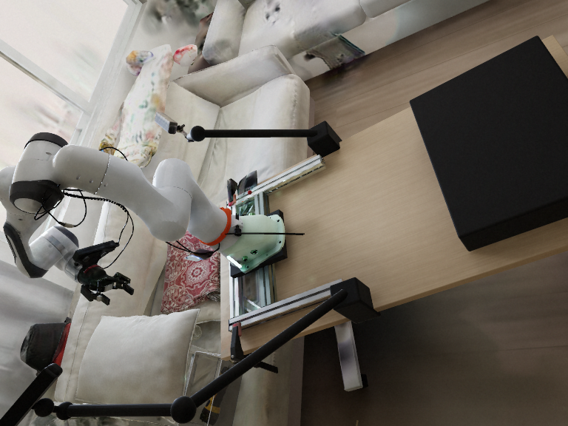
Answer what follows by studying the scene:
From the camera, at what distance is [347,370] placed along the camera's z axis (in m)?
1.86

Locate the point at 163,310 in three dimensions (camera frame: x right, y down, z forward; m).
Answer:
(-0.543, 0.442, 2.085)

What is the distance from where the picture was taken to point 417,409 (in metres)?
1.75

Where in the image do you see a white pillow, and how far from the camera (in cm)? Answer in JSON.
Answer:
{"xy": [121, 364], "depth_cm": 161.7}

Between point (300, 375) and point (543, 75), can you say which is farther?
point (300, 375)

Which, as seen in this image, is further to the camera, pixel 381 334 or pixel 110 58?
pixel 110 58

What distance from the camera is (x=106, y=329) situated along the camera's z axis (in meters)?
1.78

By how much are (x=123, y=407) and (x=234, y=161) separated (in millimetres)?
1675

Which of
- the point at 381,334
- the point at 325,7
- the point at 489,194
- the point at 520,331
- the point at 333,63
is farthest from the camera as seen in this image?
the point at 333,63

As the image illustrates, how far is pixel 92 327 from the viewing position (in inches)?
75.85

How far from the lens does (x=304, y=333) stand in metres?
1.31

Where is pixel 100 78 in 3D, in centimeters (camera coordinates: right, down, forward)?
(-105.5, -77.8, 266.2)

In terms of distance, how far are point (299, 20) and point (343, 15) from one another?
29.8 cm

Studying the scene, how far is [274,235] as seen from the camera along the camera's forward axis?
55.93 inches

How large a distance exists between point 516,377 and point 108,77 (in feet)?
8.27

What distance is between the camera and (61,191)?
112.0cm

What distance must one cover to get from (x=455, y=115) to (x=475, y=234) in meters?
0.35

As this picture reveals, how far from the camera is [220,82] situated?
265.7 cm
